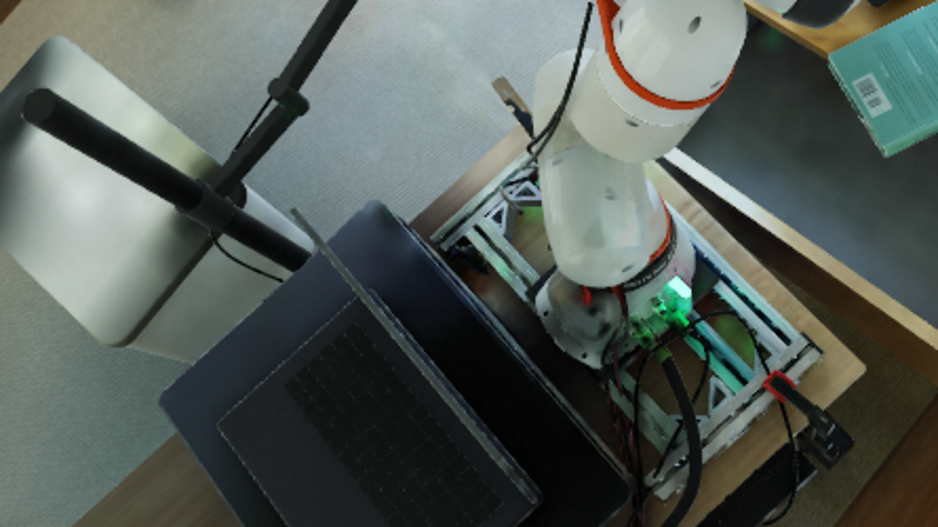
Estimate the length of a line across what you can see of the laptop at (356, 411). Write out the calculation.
Real size ≈ 25.6 cm
Endpoints: (262, 490), (426, 354)
Apparent size = √((426 - 262)² + (490 - 354)²) = 213 px
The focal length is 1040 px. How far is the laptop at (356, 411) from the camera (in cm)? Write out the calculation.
Depth = focal length · real size / apparent size = 1040 · 25.6 / 213 = 125.0 cm
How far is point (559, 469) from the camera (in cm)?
121.1
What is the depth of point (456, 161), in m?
2.38
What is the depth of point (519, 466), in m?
1.21
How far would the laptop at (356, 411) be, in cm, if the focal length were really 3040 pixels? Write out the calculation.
Depth = focal length · real size / apparent size = 3040 · 25.6 / 213 = 365.4 cm
